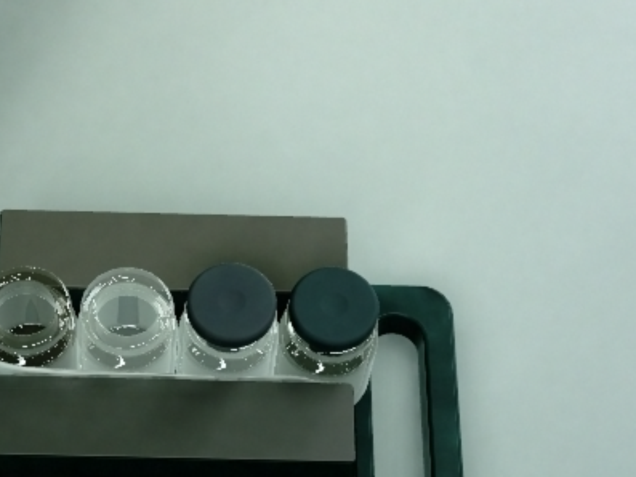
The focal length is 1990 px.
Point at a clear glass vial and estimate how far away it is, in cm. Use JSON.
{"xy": [45, 324], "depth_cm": 44.0}
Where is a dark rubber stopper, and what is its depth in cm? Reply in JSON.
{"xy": [231, 300], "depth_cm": 41.2}
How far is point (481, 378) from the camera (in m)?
0.472
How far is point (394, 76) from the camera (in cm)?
51.8
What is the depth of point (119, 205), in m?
0.491
